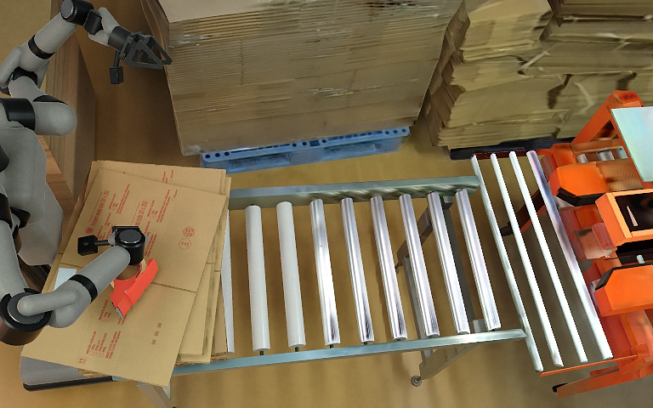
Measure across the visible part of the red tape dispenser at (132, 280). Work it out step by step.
True size ≈ 14.5 cm
Opposite edges: (113, 304), (151, 259)
Size in the image = sqrt((151 - 113)^2 + (304 - 259)^2) = 59 px
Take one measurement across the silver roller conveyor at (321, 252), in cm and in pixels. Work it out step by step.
True size ≈ 55.9 cm
Opposite edges: (316, 184), (331, 359)
Size in the image = sqrt((331 - 316)^2 + (359 - 184)^2) = 176 px
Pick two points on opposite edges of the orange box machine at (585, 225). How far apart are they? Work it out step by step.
True size ≈ 84.3 cm
Opposite edges: (560, 143), (633, 379)
Size in the image = sqrt((633 - 560)^2 + (379 - 143)^2) = 247 px
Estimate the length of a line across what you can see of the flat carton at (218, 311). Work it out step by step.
True size ≈ 17.3 cm
Opposite edges: (218, 287), (218, 352)
Size in the image = 352 - 287 = 65 px
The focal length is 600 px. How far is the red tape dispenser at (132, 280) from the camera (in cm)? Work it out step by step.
Depth = focal length * true size / size in the image = 600 * 14.5 / 59 = 147.5 cm
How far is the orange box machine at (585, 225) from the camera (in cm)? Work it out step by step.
Depth = focal length * true size / size in the image = 600 * 84.3 / 247 = 204.8 cm
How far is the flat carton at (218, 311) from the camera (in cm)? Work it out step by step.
Depth = focal length * true size / size in the image = 600 * 17.3 / 65 = 159.7 cm
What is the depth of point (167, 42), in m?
1.945
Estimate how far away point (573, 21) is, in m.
2.470
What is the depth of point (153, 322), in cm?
150.6
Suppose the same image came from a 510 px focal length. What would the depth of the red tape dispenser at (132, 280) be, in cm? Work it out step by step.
Depth = focal length * true size / size in the image = 510 * 14.5 / 59 = 125.3 cm
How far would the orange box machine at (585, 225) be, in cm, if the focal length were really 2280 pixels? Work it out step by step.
Depth = focal length * true size / size in the image = 2280 * 84.3 / 247 = 778.2 cm
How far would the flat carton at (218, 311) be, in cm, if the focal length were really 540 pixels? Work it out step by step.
Depth = focal length * true size / size in the image = 540 * 17.3 / 65 = 143.7 cm
